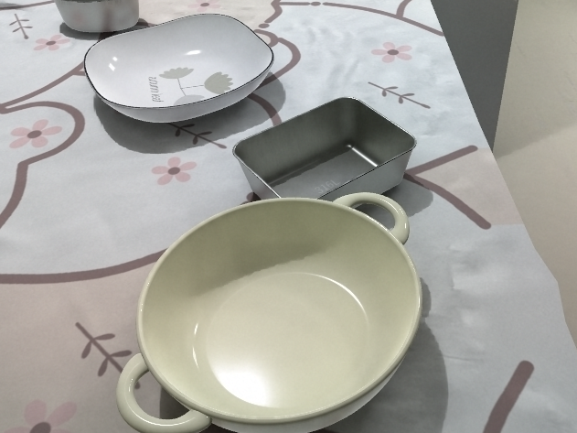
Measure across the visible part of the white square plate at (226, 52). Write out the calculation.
Physical span ≈ 18.6 cm
Opposite edges: (94, 91), (270, 46)
Span in the image = √((270 - 94)² + (91 - 46)²) = 182 px
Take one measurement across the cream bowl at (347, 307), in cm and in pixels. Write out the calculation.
Physical span ≈ 17.3 cm
Opposite edges: (135, 326), (422, 308)
Span in the image = √((422 - 135)² + (326 - 308)²) = 288 px
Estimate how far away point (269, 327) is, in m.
0.415
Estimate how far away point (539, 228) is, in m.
1.553
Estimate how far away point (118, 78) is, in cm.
65.9
